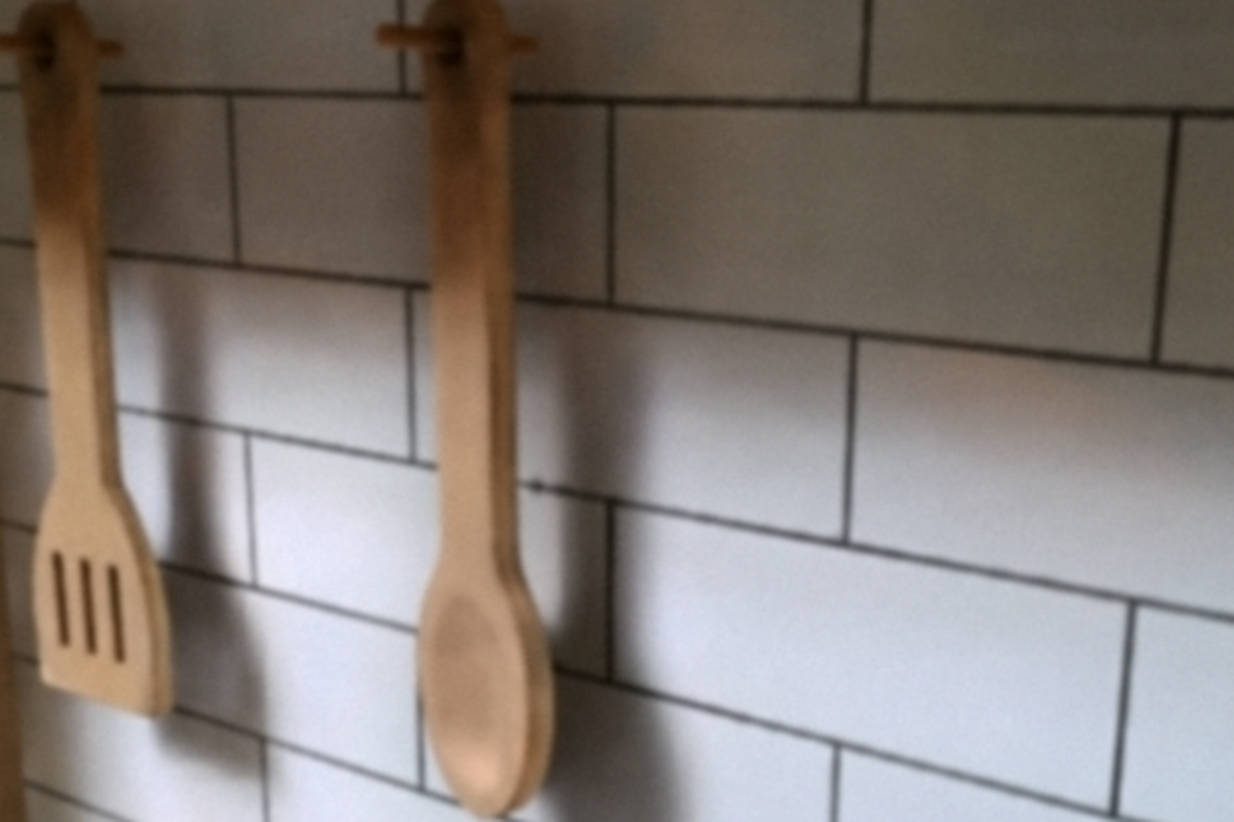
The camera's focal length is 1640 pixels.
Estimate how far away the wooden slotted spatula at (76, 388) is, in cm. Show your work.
True span ≈ 15.7 cm
Edge pixels: (36, 0), (110, 704)
Span in pixels = √((110 − 36)² + (704 − 0)²) = 708 px
Distance from the camera = focal length × true span / span in pixels = 1640 × 15.7 / 708 = 36.4 cm
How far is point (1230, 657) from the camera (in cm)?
25.0
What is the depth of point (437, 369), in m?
0.300
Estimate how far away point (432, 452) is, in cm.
33.8
